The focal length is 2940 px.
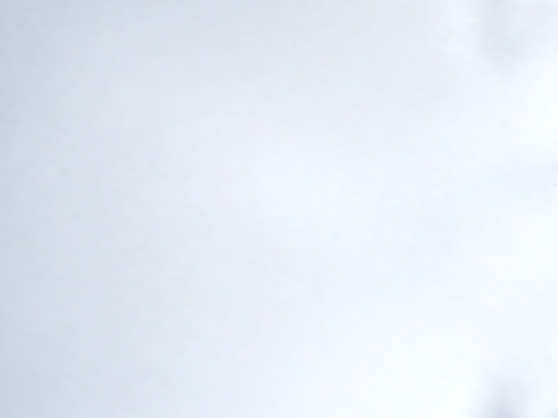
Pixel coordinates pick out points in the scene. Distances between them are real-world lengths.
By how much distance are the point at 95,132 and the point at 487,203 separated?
0.06 m

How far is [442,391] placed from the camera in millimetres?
349

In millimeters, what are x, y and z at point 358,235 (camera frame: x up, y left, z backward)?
(-3, -10, -375)

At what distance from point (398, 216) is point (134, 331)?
4.0 centimetres

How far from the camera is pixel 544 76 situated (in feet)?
1.33

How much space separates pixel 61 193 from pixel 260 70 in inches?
1.52

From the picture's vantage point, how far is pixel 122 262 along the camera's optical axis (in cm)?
37.2

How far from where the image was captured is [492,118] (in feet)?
1.30

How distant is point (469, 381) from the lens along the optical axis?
1.150 feet

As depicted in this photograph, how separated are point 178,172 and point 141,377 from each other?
43 mm

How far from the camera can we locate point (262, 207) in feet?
1.25

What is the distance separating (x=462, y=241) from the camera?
0.37 meters

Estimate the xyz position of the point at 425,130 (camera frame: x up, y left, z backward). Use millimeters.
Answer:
(10, -20, -394)

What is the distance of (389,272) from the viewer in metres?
0.37

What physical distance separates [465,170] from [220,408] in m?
0.06

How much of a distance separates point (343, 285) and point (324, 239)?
1.0 centimetres

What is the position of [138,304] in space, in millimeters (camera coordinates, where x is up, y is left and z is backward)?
(-12, 17, -365)

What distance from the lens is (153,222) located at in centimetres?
37.9
